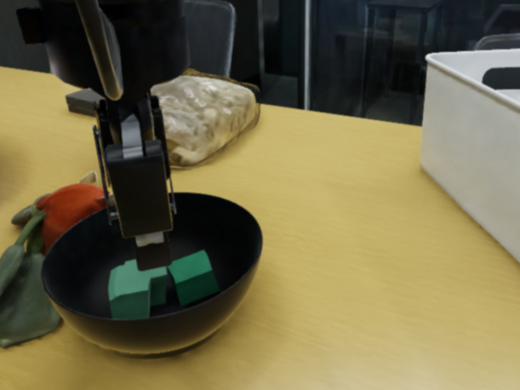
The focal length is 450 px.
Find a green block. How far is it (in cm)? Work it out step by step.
Location: (188, 269)
Endpoints: (185, 257), (200, 298)
Apparent size = sqrt((200 - 185)**2 + (298 - 257)**2) = 44 px
Actual size ~ 3.9 cm
Depth = focal length * actual size / apparent size = 450 * 3.9 / 44 = 39.9 cm
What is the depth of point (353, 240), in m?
0.50
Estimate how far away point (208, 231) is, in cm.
45.1
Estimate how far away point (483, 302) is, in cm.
41.6
